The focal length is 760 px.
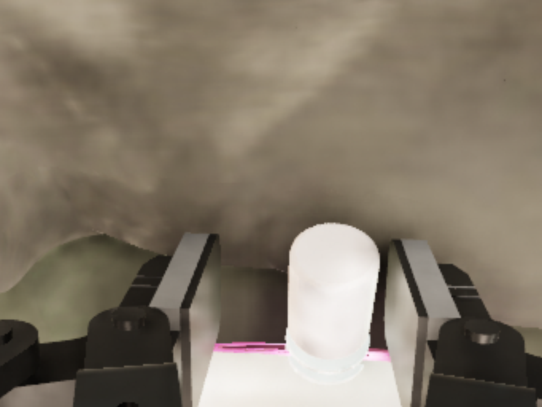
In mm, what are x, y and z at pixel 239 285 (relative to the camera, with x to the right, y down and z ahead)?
(-7, 19, 175)

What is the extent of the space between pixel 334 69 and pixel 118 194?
0.05 meters

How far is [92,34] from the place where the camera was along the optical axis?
0.11 meters

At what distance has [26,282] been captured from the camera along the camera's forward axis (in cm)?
16.8

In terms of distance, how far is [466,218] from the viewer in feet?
0.50

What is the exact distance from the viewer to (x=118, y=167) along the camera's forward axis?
14.7 centimetres

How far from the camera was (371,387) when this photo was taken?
158 mm

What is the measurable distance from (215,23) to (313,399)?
0.09 metres

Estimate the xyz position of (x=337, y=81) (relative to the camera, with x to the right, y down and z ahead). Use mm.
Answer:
(11, -20, 129)

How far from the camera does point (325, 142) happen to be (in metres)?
0.14

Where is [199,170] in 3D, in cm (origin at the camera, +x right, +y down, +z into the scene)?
(-1.4, -0.6, 14.7)

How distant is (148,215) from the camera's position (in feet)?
0.51

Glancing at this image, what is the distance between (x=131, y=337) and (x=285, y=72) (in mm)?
50

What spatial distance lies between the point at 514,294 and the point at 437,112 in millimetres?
51

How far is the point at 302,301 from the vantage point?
0.14 meters

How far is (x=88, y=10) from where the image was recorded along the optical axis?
0.350 ft

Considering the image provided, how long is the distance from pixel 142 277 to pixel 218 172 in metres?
0.03
